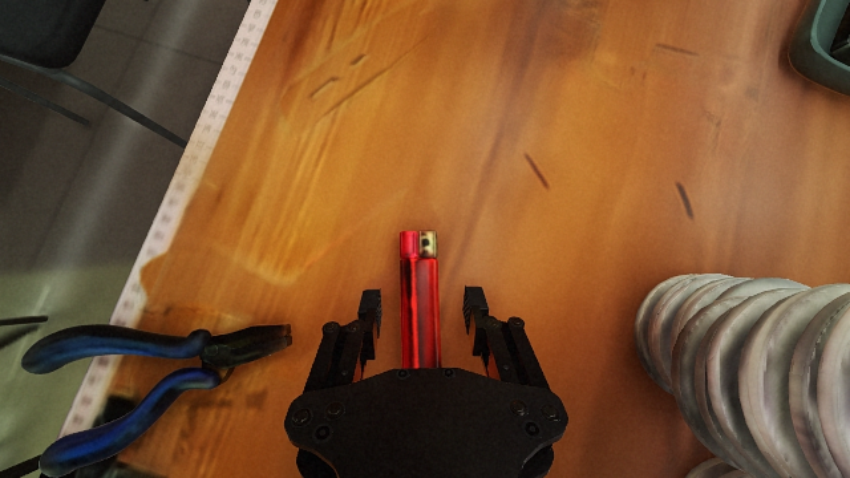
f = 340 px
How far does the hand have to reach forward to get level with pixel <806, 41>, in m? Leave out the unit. 0.084
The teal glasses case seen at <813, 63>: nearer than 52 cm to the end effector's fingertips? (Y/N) Y
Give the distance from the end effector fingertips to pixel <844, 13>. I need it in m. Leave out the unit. 0.322
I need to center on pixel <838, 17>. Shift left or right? right
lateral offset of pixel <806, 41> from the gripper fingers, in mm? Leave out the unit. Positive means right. +225
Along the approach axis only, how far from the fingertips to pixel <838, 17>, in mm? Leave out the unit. 113
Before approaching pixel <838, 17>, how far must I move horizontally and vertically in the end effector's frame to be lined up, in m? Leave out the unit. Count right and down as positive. +0.267, -0.127
